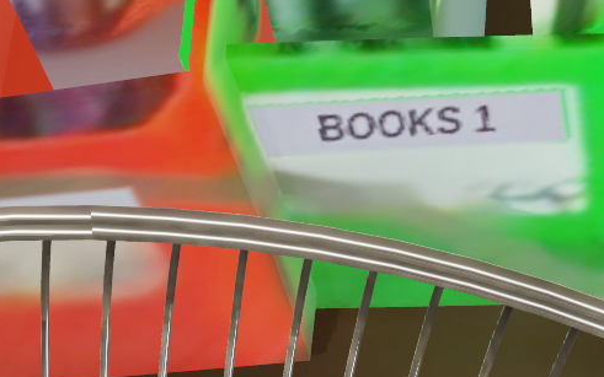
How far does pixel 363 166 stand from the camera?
0.502m

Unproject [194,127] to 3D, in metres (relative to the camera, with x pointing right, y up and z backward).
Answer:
(-0.018, 0.011, -0.456)

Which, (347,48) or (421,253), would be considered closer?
(421,253)

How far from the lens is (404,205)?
0.519 meters

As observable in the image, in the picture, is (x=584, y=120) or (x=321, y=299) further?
(x=321, y=299)

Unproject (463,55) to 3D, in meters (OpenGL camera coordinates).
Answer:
(0.028, 0.023, -0.457)

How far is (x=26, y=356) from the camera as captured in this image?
0.546 metres

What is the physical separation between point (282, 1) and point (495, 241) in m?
0.090

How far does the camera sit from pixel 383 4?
47.1cm

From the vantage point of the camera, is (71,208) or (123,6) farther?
(123,6)

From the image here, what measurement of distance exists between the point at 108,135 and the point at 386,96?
52mm

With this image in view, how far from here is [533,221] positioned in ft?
1.723

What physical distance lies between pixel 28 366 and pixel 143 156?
0.101 m

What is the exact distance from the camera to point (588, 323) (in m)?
0.422

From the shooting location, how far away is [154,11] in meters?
0.475

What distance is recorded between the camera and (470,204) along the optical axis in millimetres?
518

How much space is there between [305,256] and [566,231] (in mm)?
111
